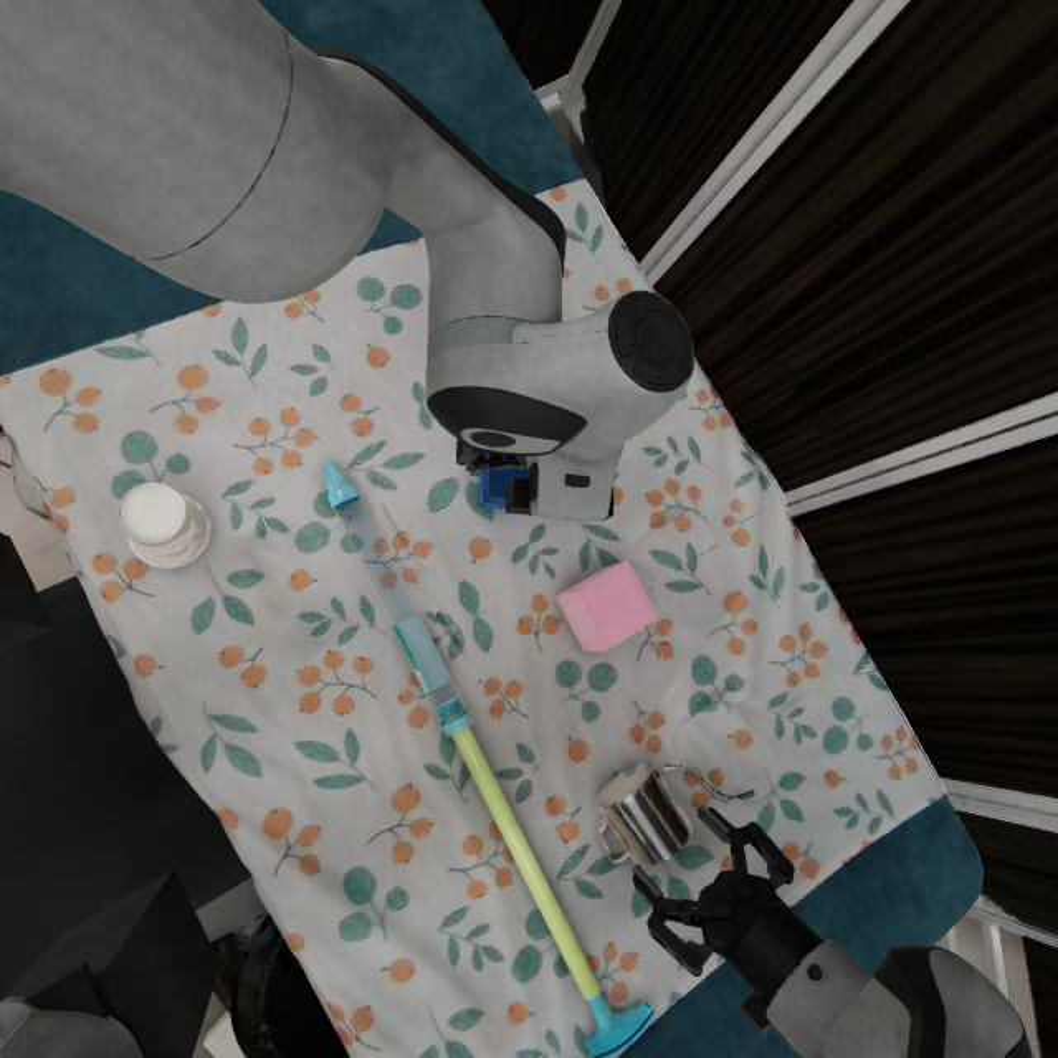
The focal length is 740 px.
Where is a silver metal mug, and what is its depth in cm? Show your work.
Location: (647, 832)
Opposite edges: (611, 780), (663, 860)
Span in the image = √((663 − 611)² + (860 − 780)²) = 95 px
True span ≈ 9.5 cm
Distance = focal length × true span ÷ span in the image = 740 × 9.5 ÷ 95 = 74.0 cm
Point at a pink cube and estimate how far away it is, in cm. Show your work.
Location: (599, 617)
Opposite edges: (572, 628), (642, 588)
Span in the image = √((642 − 572)² + (628 − 588)²) = 81 px
True span ≈ 9.2 cm
Distance = focal length × true span ÷ span in the image = 740 × 9.2 ÷ 81 = 84.0 cm
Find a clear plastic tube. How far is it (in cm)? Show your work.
Location: (417, 657)
Opposite edges: (326, 463), (461, 732)
Span in the image = √((461 − 326)² + (732 − 463)²) = 301 px
True span ≈ 30.8 cm
Distance = focal length × true span ÷ span in the image = 740 × 30.8 ÷ 301 = 75.7 cm
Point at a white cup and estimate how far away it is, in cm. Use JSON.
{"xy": [172, 538], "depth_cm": 65.9}
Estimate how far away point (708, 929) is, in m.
0.68
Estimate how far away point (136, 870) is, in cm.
114.6
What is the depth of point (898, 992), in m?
0.50
